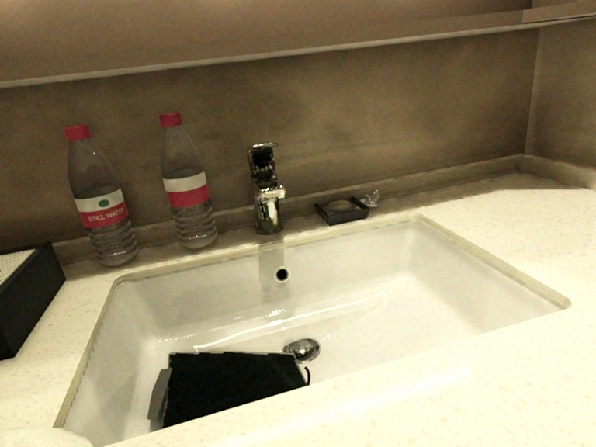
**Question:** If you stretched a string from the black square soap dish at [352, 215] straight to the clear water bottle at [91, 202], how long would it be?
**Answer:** 0.402 metres

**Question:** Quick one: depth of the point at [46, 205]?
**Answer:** 0.584 metres

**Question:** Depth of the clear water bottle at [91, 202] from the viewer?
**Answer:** 0.522 metres

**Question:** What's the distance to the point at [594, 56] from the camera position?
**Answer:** 0.611 metres

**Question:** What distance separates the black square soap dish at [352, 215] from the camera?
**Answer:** 0.624 metres

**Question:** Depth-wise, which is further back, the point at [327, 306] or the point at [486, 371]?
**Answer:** the point at [327, 306]

